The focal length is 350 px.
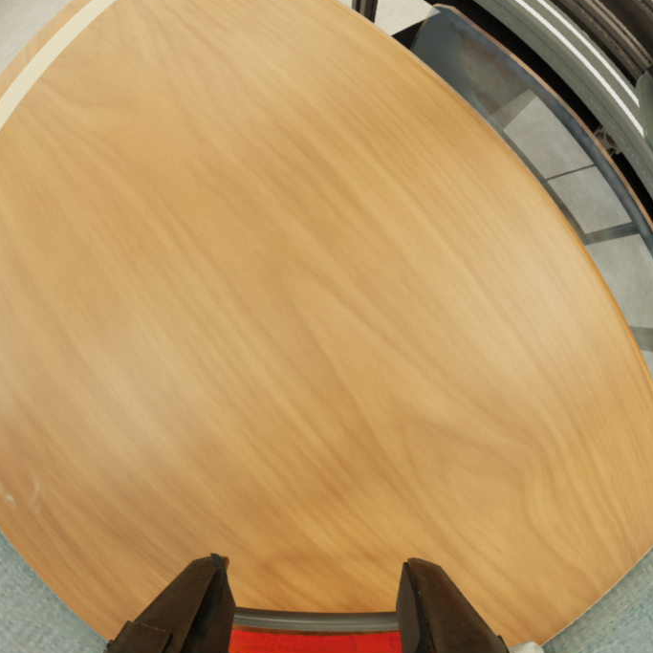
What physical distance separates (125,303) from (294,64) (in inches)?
5.29

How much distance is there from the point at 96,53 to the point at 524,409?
0.992ft

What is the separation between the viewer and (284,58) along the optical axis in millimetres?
134

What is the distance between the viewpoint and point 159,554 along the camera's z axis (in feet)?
0.483

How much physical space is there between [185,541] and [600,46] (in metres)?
0.459

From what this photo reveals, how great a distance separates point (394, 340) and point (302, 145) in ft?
0.296

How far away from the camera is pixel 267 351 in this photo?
14.1cm

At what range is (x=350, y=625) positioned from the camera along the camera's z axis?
10.3cm

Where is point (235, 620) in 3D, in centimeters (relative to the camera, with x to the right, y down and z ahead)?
(-3.7, 11.7, 10.4)

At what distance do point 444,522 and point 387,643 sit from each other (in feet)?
0.282

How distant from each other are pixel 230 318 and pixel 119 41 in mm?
182

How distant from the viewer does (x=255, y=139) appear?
0.136 meters

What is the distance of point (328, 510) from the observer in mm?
144

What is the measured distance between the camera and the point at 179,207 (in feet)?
0.454

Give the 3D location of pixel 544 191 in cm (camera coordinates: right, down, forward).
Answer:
(10.2, -6.5, 13.7)

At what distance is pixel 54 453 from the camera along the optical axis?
0.478 ft

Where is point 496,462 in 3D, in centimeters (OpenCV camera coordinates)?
(7.8, 6.2, 14.2)

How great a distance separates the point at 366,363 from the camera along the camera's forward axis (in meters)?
0.141
